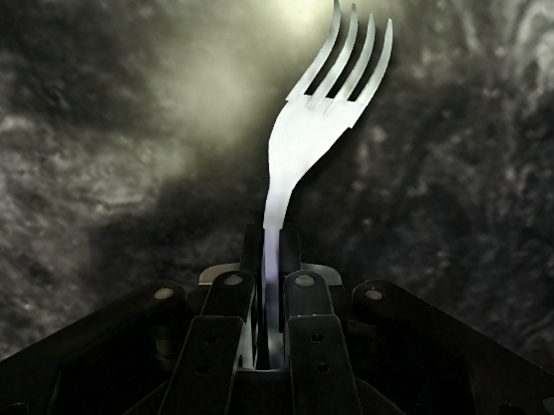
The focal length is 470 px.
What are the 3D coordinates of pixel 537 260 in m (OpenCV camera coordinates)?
(0.105, 0.021, 0.187)

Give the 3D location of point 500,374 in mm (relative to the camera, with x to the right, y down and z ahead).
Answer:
(46, 34, 95)

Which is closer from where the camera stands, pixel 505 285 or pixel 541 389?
pixel 541 389

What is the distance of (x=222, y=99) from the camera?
0.537 ft

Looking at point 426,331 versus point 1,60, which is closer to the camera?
point 426,331

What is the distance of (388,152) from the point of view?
17.0cm

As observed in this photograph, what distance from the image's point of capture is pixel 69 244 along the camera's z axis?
0.615 feet

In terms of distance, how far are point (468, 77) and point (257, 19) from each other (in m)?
0.074

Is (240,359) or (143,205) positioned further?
(143,205)

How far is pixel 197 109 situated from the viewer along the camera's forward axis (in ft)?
0.542

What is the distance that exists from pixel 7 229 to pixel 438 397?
165mm

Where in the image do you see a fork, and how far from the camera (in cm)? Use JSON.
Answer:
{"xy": [315, 134], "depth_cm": 15.7}

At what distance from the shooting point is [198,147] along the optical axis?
0.171 metres

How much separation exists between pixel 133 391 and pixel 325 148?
0.303ft

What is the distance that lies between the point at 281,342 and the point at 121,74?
0.115m

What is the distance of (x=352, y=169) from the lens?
0.567 feet

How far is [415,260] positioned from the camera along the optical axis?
0.188m

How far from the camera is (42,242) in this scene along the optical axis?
18.7 cm
